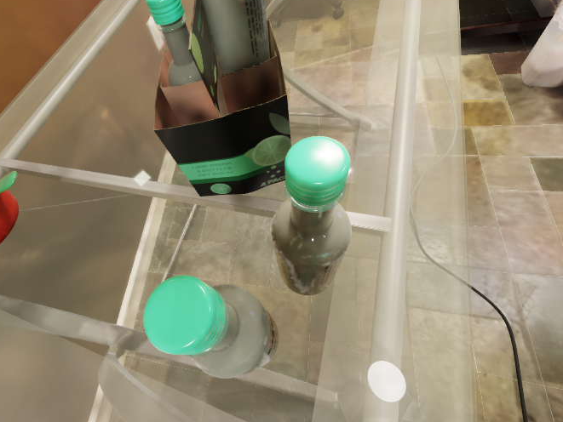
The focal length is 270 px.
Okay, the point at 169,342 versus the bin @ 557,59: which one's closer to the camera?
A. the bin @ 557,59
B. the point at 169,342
B
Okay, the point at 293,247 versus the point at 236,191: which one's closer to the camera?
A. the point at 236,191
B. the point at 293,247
B
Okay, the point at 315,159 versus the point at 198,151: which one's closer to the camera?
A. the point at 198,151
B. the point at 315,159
B
